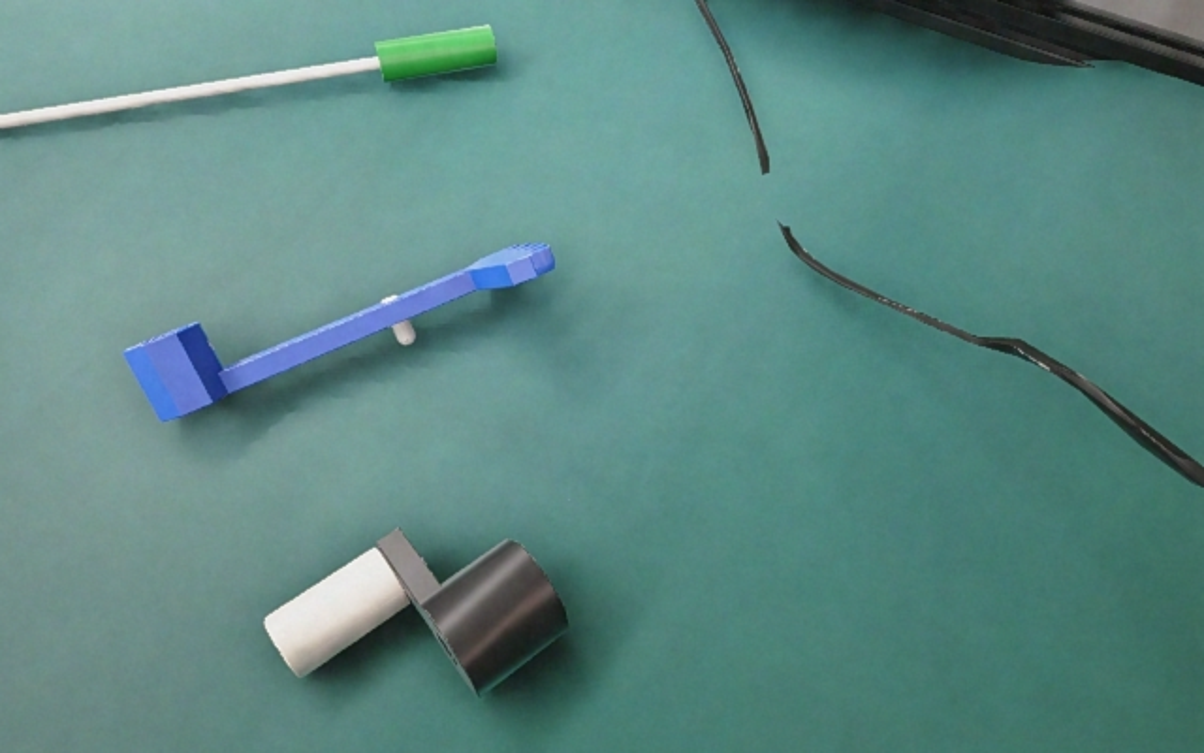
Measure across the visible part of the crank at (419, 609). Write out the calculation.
Physical size ≈ 5.8 cm
Edge pixels: (297, 596), (569, 625)
Size in the image = √((569 − 297)² + (625 − 596)²) = 274 px
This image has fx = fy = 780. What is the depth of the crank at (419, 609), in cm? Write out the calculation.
Depth = focal length × physical size / size in the image = 780 × 5.8 / 274 = 16.5 cm
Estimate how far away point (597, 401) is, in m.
0.213
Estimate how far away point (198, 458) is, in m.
0.198
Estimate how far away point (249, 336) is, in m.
0.220
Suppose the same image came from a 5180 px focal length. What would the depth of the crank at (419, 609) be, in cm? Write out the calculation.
Depth = focal length × physical size / size in the image = 5180 × 5.8 / 274 = 109.6 cm
